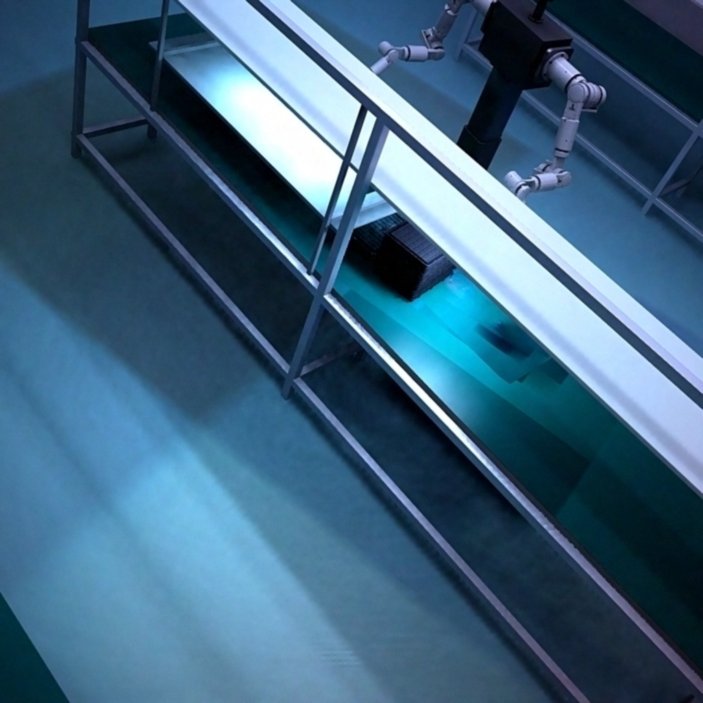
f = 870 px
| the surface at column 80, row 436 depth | 3.41 meters |
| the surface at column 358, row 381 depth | 3.99 meters |
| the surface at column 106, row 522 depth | 3.20 meters |
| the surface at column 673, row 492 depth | 3.11 meters |
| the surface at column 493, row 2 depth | 3.65 meters |
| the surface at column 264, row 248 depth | 4.40 meters |
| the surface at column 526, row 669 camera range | 3.28 meters |
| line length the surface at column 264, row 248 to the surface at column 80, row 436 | 1.45 meters |
